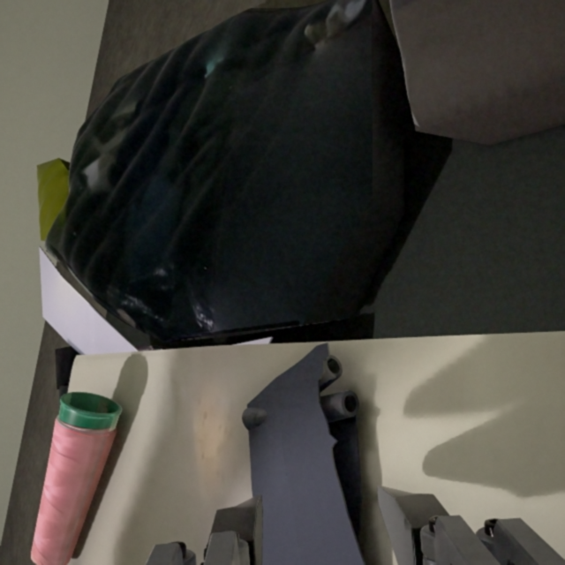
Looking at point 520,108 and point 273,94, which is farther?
point 273,94

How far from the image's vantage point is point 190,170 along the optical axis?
4.799 feet

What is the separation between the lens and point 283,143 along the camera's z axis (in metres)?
1.24

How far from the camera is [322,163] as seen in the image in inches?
45.97

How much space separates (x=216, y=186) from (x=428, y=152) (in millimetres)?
445

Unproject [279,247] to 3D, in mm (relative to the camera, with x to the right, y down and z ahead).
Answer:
(-6, -65, 1185)

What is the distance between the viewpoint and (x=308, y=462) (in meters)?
0.25

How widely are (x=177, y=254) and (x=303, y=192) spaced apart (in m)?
0.37

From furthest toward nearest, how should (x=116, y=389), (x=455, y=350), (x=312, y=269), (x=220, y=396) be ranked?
(x=312, y=269) > (x=116, y=389) > (x=220, y=396) > (x=455, y=350)

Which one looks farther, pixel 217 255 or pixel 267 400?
pixel 217 255

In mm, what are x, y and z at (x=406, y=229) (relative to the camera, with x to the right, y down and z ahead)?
(250, -108, 1292)

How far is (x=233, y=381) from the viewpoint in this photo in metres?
0.33

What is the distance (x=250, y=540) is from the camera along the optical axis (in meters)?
0.17

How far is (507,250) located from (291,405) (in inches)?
36.48

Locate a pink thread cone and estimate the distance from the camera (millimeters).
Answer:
(71, 482), 390 millimeters

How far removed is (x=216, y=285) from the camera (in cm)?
129.6

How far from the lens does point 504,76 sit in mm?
958

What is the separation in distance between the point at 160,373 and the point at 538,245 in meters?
0.84
